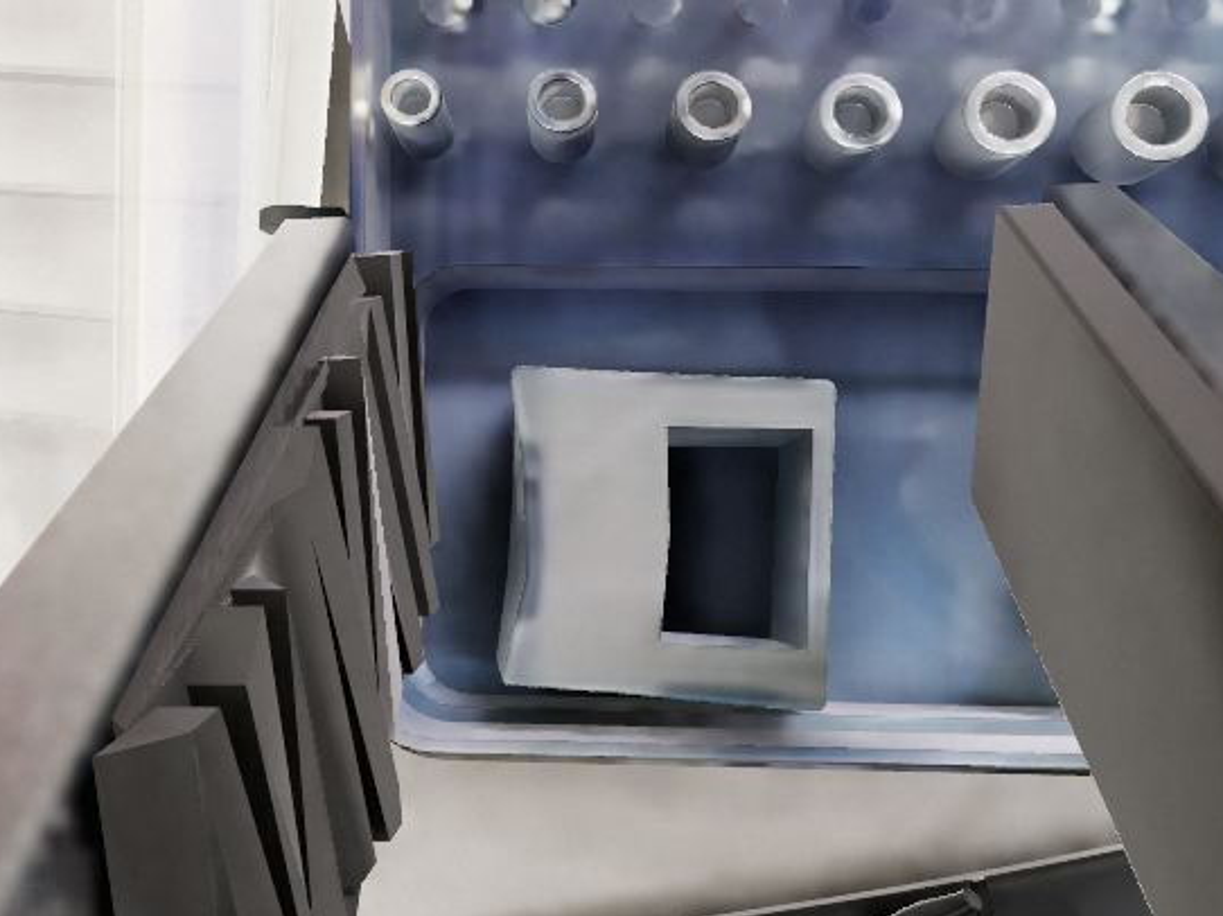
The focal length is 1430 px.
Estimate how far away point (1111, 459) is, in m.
0.062
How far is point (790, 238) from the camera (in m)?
0.111
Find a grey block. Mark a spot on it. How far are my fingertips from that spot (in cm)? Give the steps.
Where the fingertips would meet: at (700, 371), depth ≈ 8.5 cm
Grey block: at (592, 450), depth ≈ 10.4 cm
Ahead = object depth − fingertip depth = 10.4 − 8.5 = 1.9 cm
Right of the fingertips ≈ -0.7 cm
Down from the fingertips ≈ 0.3 cm
Distance = √(ahead² + right² + down²) = √(1.9² + (-0.7)² + 0.3²) = 2.0 cm
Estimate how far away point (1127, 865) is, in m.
0.145
